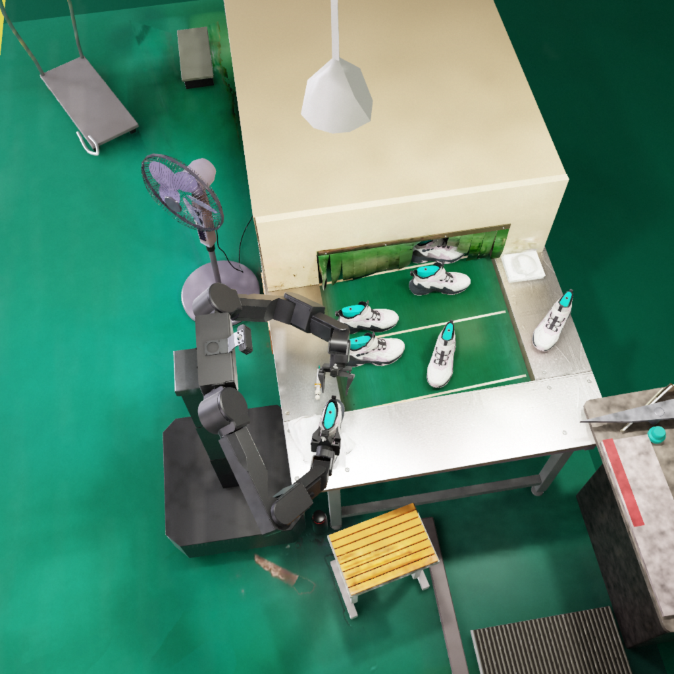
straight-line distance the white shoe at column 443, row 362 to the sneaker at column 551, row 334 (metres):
0.5
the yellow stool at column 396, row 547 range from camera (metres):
2.9
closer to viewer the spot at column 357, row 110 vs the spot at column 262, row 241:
spot at column 357, row 110
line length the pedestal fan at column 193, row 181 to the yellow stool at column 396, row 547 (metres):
1.7
